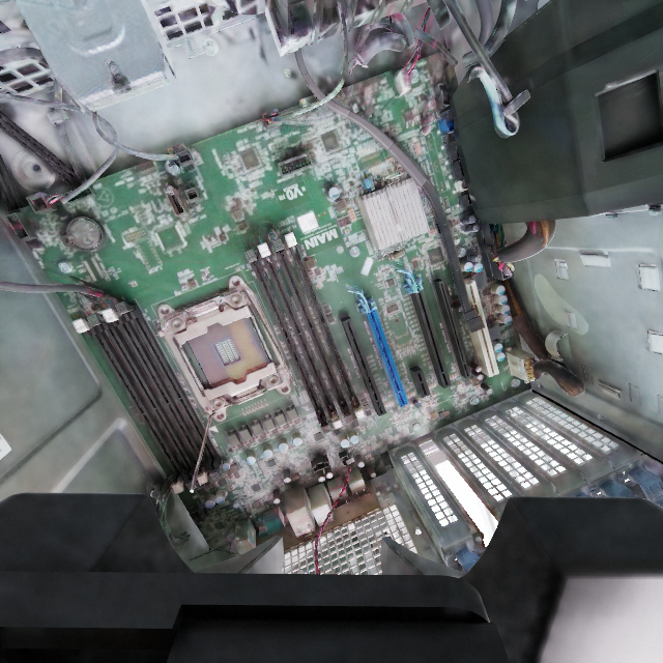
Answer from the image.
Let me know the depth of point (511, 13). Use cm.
18.3 centimeters.
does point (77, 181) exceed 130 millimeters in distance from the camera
Yes.
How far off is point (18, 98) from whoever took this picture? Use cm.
21.5 centimeters.
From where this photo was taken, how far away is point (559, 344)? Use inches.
11.2 inches.
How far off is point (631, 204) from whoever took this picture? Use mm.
170 millimeters.
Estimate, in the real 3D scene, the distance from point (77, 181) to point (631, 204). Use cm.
33.0 centimeters.
